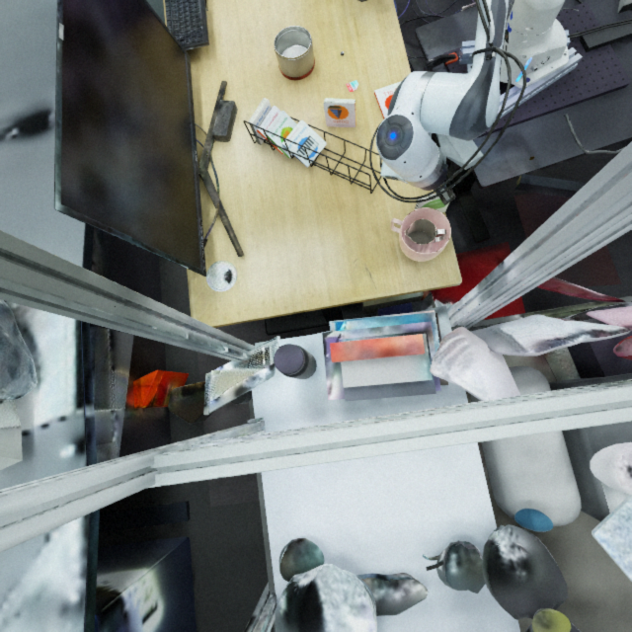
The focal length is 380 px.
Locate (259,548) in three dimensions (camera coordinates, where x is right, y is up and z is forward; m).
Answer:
(-0.245, -1.004, 1.660)

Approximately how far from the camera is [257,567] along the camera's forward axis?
5.402ft

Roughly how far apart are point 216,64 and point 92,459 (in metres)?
1.292

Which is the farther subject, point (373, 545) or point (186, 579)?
point (186, 579)

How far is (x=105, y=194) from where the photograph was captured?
29.58 inches

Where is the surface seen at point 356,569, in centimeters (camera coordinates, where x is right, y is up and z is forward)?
(10.4, -64.0, 97.1)

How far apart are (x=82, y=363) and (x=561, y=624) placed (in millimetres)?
1319

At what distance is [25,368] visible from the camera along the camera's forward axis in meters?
1.097

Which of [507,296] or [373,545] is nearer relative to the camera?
[507,296]

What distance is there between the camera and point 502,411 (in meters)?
0.457

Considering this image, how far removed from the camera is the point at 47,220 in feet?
4.161

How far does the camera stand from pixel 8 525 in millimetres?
299

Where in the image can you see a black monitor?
[148,156]

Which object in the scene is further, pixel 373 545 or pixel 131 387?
pixel 131 387

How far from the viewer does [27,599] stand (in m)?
1.040

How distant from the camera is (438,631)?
0.925 meters

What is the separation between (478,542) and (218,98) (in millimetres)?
1463

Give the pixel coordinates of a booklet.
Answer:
(343,111)

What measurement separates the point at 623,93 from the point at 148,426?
2.020 metres
